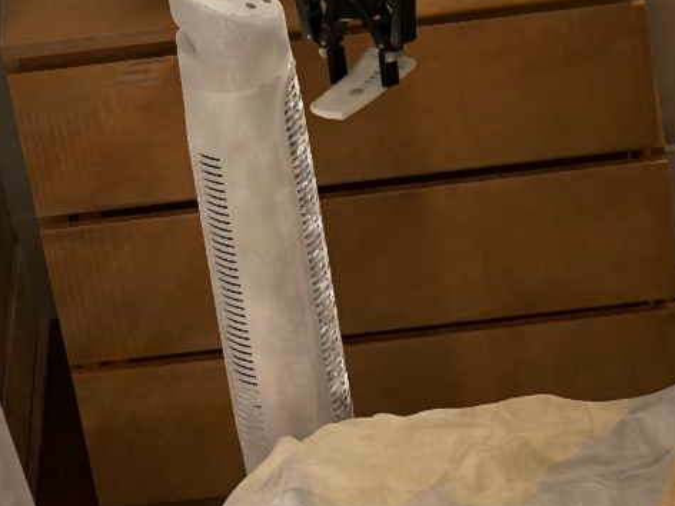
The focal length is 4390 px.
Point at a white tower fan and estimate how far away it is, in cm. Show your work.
Location: (239, 200)
Edges: (201, 222), (318, 202)
Span in pixels = sqrt((318 - 201)**2 + (222 - 202)**2) = 119 px
Physical span ~ 13.6 cm
Depth = focal length * physical span / span in pixels = 4390 * 13.6 / 119 = 501.7 cm
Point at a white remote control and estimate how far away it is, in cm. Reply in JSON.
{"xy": [332, 100], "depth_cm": 439.7}
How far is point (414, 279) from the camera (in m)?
5.497
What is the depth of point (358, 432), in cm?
464.2
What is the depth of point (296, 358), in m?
5.107
